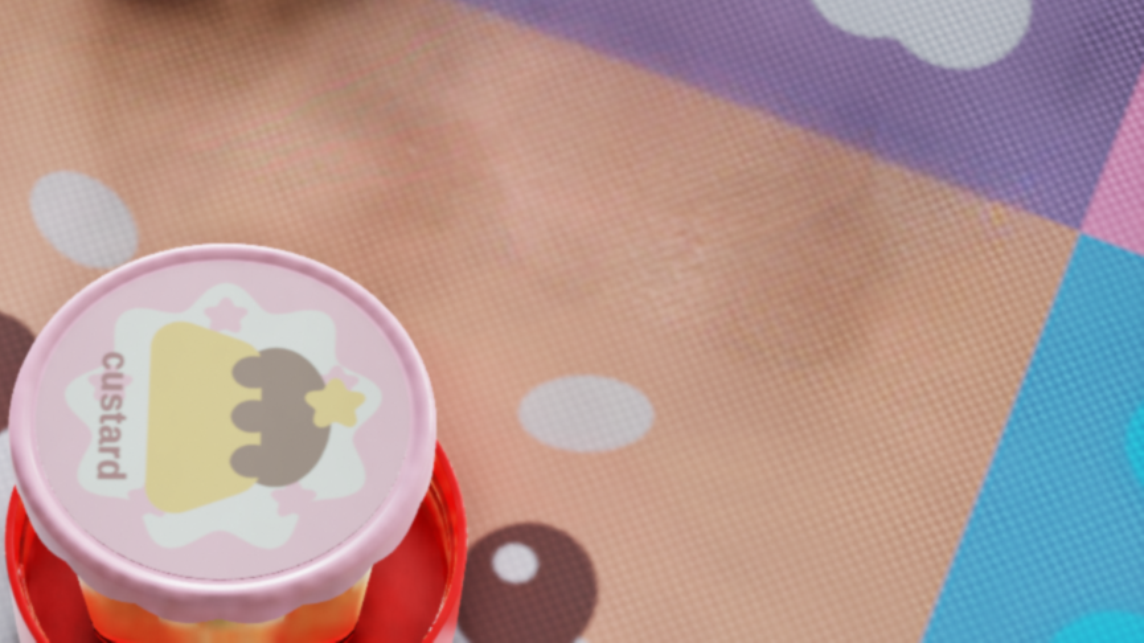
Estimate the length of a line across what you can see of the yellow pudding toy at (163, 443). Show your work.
Real size ≈ 5.6 cm
Edges: (9, 443), (434, 443)
Size in pixels = 434 − 9 = 425 px
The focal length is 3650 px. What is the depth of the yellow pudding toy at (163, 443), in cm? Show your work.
Distance = focal length × real size ÷ size in pixels = 3650 × 5.6 ÷ 425 = 48.1 cm
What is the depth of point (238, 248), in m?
0.503
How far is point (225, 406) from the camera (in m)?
0.488
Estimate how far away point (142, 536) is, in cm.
47.6
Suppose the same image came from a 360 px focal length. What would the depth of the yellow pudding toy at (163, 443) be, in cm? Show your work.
Distance = focal length × real size ÷ size in pixels = 360 × 5.6 ÷ 425 = 4.7 cm
